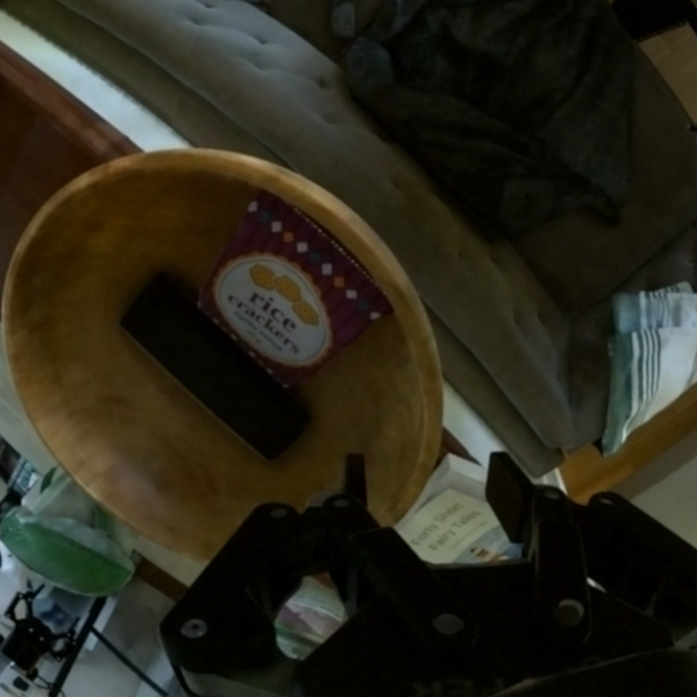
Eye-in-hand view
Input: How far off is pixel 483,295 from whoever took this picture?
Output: 65.5 cm
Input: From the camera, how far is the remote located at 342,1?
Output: 65.6 cm
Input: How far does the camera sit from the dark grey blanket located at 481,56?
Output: 62.5 cm
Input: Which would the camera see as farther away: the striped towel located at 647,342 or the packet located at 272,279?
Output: The striped towel
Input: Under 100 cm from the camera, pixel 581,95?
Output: Yes
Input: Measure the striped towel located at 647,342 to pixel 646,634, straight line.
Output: 76.1 cm
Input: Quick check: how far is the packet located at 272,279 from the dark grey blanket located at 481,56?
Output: 72.7 cm
